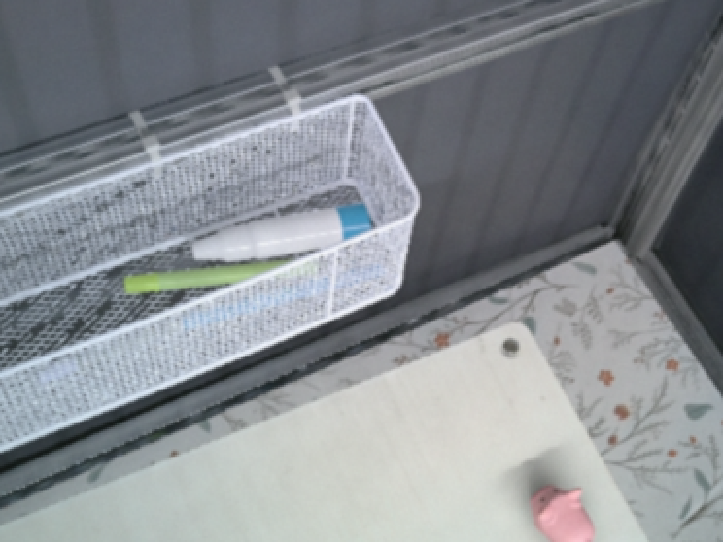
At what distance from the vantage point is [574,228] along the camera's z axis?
4.202 ft

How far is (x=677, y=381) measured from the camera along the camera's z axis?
1.180m

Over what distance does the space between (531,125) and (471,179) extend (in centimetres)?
8.0

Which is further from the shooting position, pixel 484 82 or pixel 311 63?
pixel 484 82

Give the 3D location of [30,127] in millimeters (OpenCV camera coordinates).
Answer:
(-197, -86, 704)

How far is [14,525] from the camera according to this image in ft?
2.381

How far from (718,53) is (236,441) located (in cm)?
55.0

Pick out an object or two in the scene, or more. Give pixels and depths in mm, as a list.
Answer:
- white cylinder (263, 236): 794 mm
- pink toy (578, 531): 714 mm
- green pen (210, 274): 794 mm
- white mesh basket (88, 342): 672 mm

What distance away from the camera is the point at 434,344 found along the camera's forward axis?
118.4cm

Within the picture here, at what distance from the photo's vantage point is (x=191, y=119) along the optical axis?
74.3 centimetres

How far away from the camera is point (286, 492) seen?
744 millimetres

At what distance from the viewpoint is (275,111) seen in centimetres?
74.4

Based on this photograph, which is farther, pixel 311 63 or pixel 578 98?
pixel 578 98

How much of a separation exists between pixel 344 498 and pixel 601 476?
17.2 cm

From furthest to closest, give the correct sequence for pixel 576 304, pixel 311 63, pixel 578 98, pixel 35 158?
pixel 576 304, pixel 578 98, pixel 311 63, pixel 35 158

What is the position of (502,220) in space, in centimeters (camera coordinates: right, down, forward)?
(14.4, -5.2, 117.1)

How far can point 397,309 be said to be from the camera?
48.07 inches

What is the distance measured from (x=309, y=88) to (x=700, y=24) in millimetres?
407
